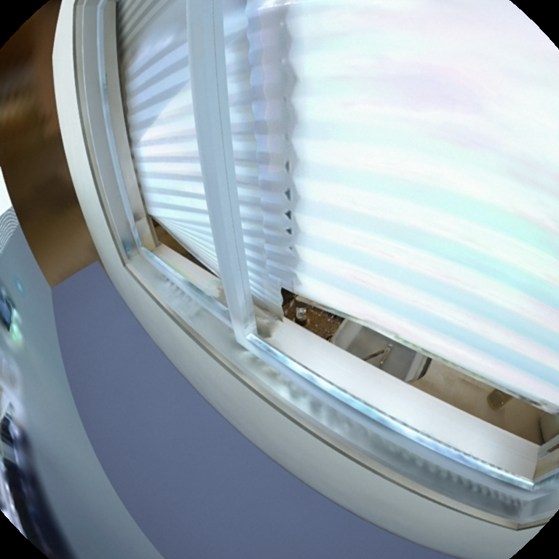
Find the depth of pixel column 444, row 397. Give it in cm. Digits only.
51.3

Give the depth of pixel column 299, row 322 relative to the camera. Give it in cm. Digits only.
61.1

What's nearer the camera in this picture, pixel column 163, row 321 or pixel column 426, row 493?
pixel column 426, row 493

